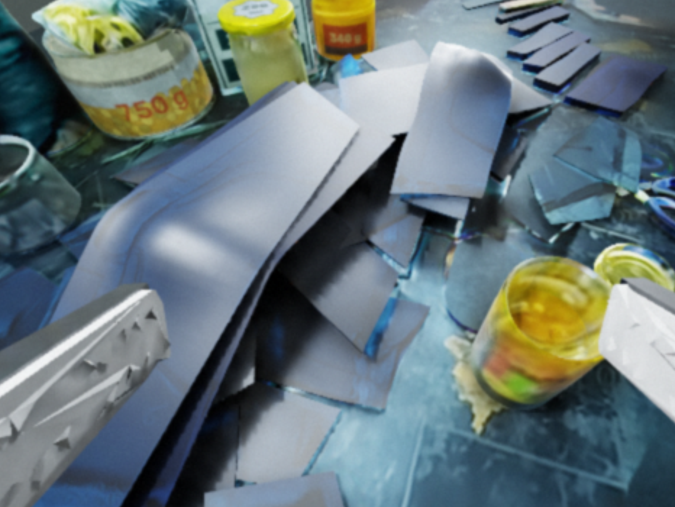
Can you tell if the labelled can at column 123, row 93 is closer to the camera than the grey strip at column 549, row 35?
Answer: Yes.
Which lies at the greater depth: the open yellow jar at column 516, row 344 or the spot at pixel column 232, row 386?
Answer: The spot at pixel column 232, row 386.
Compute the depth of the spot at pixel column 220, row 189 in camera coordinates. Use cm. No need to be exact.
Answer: 22 centimetres.
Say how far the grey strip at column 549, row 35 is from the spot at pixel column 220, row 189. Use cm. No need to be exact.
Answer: 56 centimetres.
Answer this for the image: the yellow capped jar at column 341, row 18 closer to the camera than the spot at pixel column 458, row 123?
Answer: No.
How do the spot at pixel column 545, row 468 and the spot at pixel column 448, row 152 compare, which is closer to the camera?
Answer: The spot at pixel column 545, row 468.
